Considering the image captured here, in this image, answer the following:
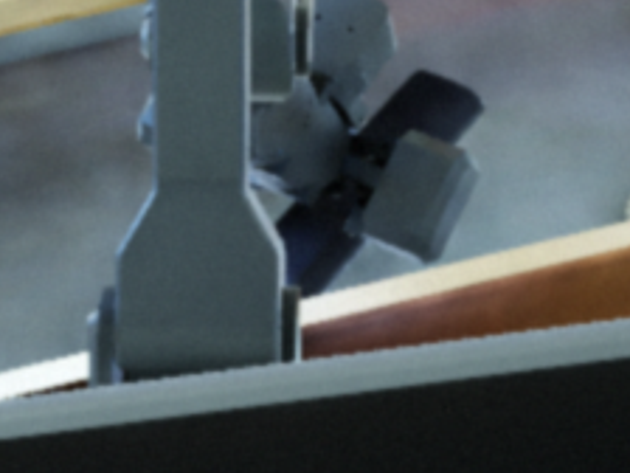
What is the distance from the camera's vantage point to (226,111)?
127.1 cm

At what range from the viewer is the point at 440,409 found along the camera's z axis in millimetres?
929

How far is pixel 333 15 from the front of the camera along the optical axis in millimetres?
1622

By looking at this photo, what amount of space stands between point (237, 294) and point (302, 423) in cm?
34.9

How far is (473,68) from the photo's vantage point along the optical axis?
6.317 feet

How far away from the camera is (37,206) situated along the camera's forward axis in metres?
1.851

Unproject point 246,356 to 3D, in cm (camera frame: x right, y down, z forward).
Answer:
(-2.9, 5.0, 127.2)

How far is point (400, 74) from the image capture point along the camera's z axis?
1.923 meters

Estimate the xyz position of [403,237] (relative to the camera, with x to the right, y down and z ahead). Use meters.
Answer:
(0.046, 0.001, 1.596)

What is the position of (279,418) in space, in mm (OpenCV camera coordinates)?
(-11, 55, 922)

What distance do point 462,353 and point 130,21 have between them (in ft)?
3.458

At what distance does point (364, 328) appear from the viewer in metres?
1.549

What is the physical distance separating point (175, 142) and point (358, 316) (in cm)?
29.1

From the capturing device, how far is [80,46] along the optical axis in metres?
1.948

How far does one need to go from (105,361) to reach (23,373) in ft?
0.809

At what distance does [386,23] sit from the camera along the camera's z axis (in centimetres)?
161.8
